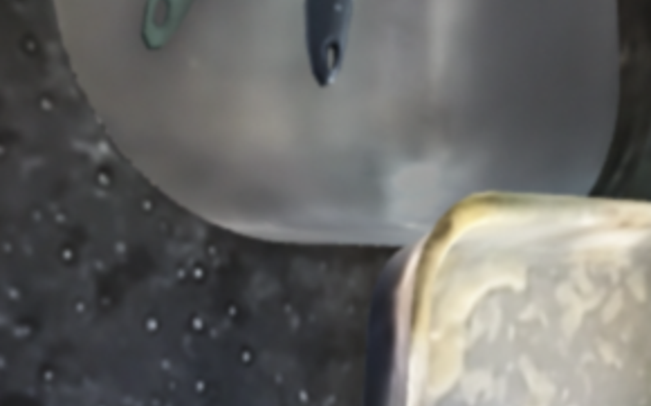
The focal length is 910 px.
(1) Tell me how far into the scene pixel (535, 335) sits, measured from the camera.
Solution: ~33.3 centimetres
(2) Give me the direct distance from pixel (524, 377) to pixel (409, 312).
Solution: ~8.4 centimetres
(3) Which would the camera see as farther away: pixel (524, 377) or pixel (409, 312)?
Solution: pixel (524, 377)
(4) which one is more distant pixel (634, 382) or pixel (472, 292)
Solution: pixel (634, 382)
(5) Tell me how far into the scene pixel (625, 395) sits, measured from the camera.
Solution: ~36.1 centimetres
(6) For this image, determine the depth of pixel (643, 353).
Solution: ~36.9 centimetres
